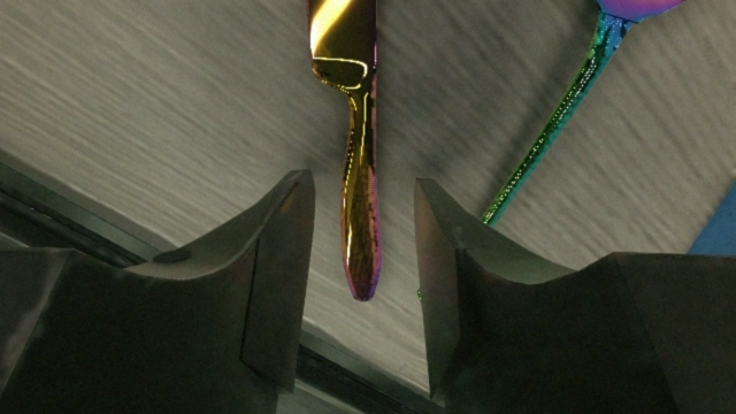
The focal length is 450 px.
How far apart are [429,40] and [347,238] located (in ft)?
0.256

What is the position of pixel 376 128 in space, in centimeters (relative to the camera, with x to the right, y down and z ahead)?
(0.3, -2.6, 14.6)

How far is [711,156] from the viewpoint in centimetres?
14.9

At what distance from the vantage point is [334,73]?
13.1 centimetres

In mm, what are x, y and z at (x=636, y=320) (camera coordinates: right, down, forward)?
(20, 9, 34)

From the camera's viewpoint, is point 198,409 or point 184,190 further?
point 184,190

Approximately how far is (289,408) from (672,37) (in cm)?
25.3

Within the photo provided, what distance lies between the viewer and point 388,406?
28.9 centimetres

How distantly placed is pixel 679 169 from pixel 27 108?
218 mm

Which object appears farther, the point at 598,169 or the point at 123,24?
the point at 598,169

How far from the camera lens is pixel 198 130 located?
0.487 ft

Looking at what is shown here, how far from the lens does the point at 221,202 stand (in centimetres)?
16.8

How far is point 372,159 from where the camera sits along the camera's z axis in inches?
5.84

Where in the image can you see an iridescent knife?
(329, 33)

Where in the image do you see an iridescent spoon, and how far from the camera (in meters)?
(630, 13), 0.110 meters

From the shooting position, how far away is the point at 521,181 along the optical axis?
0.144 metres

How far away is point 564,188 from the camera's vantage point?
15.9 centimetres

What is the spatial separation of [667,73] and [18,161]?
215mm

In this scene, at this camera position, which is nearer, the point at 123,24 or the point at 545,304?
the point at 545,304
